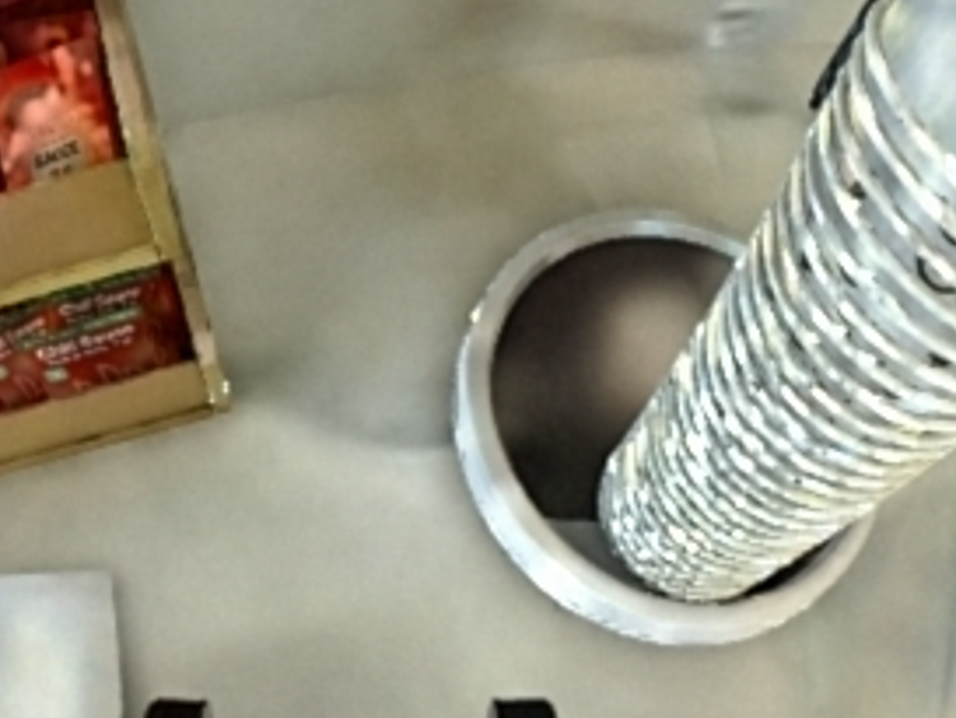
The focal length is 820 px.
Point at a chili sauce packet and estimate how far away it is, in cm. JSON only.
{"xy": [110, 348], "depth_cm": 34.7}
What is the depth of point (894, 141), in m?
0.14
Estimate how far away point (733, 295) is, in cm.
22.0
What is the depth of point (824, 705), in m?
0.32
